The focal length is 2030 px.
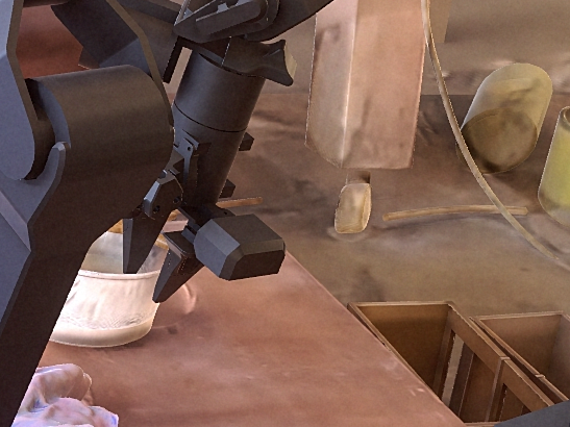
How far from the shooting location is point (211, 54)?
143.8 centimetres

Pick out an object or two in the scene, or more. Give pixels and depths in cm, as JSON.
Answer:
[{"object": "cylindrical container", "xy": [519, 99], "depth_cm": 313.1}]

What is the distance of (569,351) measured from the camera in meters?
2.197

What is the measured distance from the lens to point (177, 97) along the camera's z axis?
4.796 feet

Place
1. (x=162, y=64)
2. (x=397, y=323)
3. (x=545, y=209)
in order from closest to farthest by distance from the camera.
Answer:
(x=162, y=64), (x=397, y=323), (x=545, y=209)

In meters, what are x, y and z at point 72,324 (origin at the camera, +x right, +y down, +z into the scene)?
(-0.162, 0.085, 1.547)

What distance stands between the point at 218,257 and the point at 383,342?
0.661 m

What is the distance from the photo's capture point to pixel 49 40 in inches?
103.69

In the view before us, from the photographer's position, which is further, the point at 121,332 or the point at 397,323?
the point at 397,323

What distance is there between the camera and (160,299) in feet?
5.012

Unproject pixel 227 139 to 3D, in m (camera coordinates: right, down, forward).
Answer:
(-0.041, -0.054, 1.459)

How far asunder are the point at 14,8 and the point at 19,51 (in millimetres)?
1706

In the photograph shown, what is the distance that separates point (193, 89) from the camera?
1.446 metres

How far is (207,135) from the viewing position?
1.453 m

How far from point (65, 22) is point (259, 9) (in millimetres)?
420

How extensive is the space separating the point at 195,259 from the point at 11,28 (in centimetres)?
60.0

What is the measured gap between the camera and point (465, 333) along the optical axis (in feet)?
7.084

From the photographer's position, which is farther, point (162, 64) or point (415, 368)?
point (415, 368)
